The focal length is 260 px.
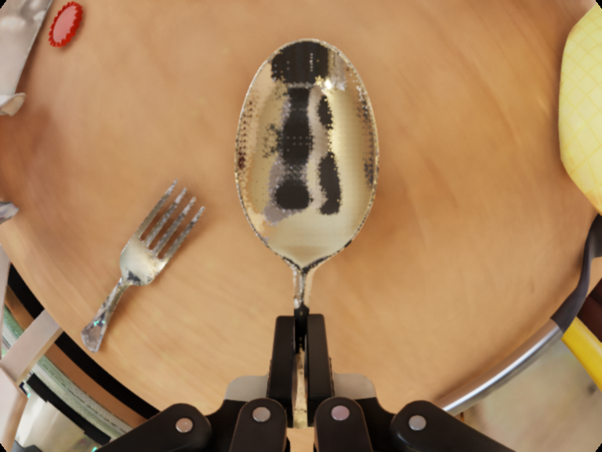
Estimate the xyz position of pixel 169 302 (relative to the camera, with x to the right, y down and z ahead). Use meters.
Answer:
(-0.082, 0.048, 0.140)

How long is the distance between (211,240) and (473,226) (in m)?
0.138

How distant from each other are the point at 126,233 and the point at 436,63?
18.4 centimetres

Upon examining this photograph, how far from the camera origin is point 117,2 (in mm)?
76

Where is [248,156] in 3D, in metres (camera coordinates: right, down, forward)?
(-0.015, -0.020, 0.072)

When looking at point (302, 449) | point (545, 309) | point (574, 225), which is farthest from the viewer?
point (302, 449)

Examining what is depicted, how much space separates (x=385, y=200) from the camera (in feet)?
0.372

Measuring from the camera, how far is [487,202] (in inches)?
4.37

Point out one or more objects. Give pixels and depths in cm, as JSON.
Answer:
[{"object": "spoon", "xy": [309, 135], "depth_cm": 7.2}, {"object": "silver fork", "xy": [146, 267], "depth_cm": 12.8}, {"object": "black spatula", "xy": [563, 319], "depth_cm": 11.0}]

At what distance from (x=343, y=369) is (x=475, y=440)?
0.131 meters

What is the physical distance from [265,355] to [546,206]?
0.209 m

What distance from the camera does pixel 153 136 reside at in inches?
4.15

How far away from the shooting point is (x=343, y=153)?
7.2 centimetres

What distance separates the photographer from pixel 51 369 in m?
0.223

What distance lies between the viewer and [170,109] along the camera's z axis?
0.101m

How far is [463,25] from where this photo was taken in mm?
80

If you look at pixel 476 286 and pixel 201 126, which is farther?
pixel 476 286

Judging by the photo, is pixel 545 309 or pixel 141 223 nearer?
pixel 141 223
